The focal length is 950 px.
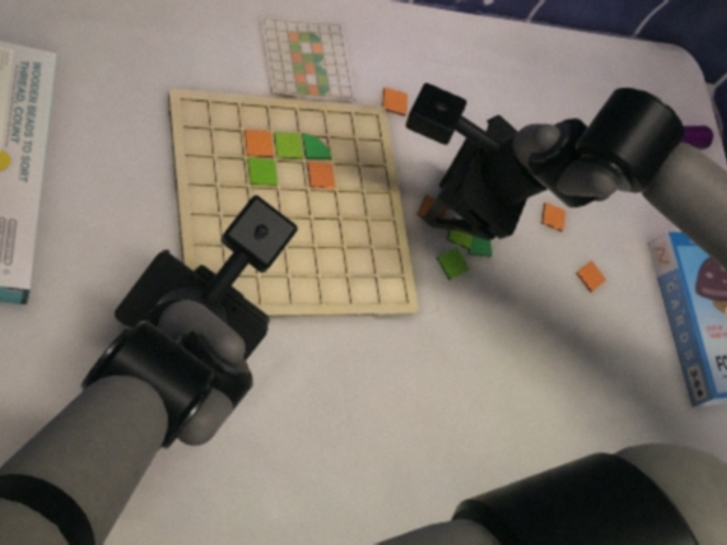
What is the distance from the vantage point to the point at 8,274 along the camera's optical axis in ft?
2.428

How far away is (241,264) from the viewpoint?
70.0cm

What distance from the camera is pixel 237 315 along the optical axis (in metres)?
0.726

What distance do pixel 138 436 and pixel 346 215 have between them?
44.9 centimetres

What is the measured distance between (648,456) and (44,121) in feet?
2.002

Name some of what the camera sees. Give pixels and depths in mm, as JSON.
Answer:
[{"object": "pattern card", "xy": [323, 76], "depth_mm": 965}, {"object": "blue card game box", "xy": [671, 289], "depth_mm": 1027}]

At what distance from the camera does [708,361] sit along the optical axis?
98.9 centimetres

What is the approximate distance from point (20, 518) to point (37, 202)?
1.384 feet

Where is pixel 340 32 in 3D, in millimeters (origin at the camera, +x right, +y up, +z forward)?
(-24, 250, 992)

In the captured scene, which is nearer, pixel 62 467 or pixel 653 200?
pixel 62 467

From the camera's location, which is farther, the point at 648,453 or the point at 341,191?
the point at 341,191

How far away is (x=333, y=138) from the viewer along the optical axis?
938mm

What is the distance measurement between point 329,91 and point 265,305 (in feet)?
0.811

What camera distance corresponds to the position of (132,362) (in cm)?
54.9

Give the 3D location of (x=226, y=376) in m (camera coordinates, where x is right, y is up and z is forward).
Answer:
(-0.087, -0.066, 0.609)

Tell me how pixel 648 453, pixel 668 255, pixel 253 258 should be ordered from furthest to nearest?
pixel 668 255 → pixel 253 258 → pixel 648 453

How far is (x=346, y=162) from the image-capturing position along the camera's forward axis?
3.055ft

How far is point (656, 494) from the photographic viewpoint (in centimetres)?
32.9
